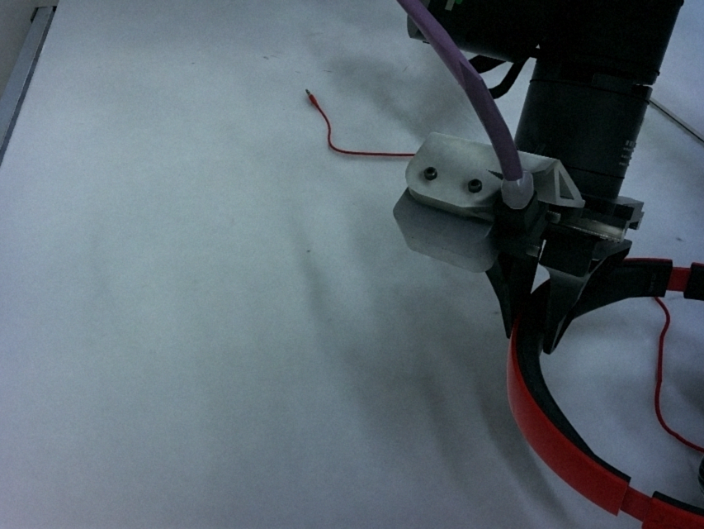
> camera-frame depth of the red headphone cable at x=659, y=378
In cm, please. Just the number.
40.0
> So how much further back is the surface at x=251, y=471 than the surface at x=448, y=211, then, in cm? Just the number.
11.0
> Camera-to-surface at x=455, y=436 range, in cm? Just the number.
37.0
